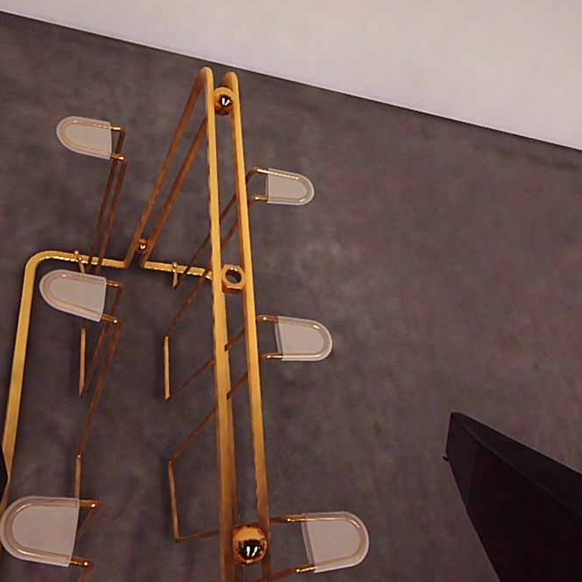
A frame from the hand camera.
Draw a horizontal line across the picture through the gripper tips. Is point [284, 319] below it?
nope

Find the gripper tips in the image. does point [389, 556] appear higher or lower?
lower

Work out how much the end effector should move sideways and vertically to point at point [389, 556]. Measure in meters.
right by 0.101m / down by 0.200m

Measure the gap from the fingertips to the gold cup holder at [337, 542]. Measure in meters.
around 0.102m

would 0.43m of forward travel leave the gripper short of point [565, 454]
nope

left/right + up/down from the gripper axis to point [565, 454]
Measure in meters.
right by 0.263m / down by 0.194m

